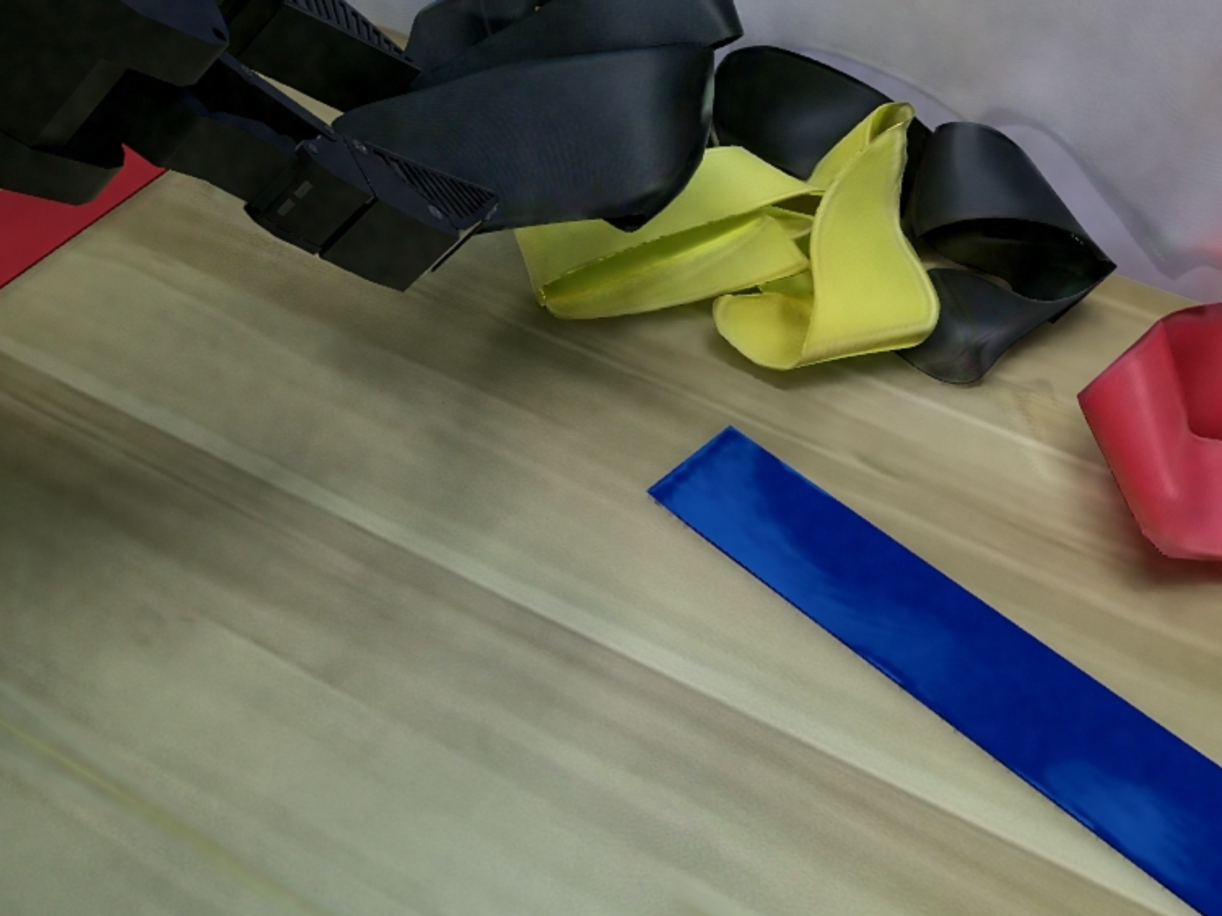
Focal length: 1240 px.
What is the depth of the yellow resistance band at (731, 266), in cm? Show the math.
True size ≈ 15.3 cm
Edges: (550, 312), (899, 225)
Size in pixels = √((899 - 550)² + (312 - 225)²) = 360 px
Distance = focal length × true size / size in pixels = 1240 × 15.3 / 360 = 52.7 cm
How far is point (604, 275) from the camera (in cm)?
53.2
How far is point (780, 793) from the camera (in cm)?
38.4
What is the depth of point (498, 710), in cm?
39.8
